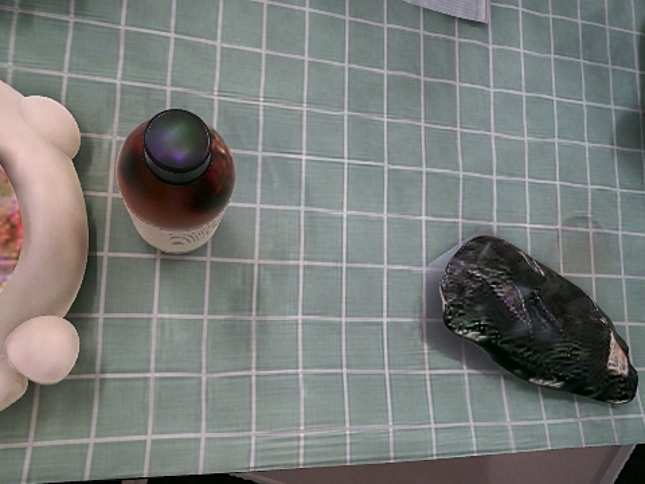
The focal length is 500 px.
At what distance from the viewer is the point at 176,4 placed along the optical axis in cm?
43.3

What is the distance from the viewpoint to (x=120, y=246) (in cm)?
39.5

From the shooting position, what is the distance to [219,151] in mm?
265

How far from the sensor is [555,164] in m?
0.523

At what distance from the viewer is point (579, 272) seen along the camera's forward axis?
514 mm

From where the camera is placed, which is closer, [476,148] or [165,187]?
[165,187]

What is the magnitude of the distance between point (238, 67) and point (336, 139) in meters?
0.105

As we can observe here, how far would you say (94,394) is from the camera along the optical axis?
0.370 meters

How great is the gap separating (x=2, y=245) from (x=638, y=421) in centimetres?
57.0

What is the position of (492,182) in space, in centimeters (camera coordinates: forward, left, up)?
(49.7, -16.8, 5.9)

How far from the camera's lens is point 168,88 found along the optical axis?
0.421 m

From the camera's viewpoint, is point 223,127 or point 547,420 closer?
point 223,127

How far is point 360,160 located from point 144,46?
20.7 cm

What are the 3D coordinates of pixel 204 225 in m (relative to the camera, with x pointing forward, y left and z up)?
(0.290, 0.067, 0.010)

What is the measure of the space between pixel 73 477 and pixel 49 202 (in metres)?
0.190

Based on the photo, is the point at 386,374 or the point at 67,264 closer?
the point at 67,264

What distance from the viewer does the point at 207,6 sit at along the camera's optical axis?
44.1 cm
